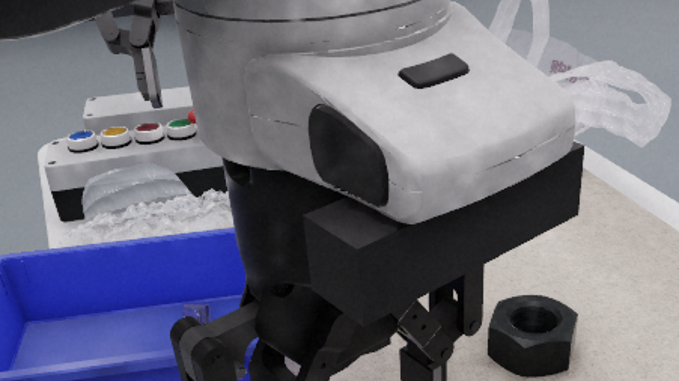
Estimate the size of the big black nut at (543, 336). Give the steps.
Actual span ≈ 5.6 cm
Opposite edges: (488, 336), (575, 336)
Apparent span = 575 − 488 = 87 px
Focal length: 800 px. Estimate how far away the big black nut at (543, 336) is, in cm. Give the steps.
Depth = focal length × actual span / apparent span = 800 × 5.6 / 87 = 51.5 cm
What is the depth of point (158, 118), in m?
0.93
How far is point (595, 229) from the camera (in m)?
0.69
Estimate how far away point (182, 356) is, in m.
0.29
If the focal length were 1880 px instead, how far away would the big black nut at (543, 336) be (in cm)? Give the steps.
Depth = focal length × actual span / apparent span = 1880 × 5.6 / 87 = 121.0 cm
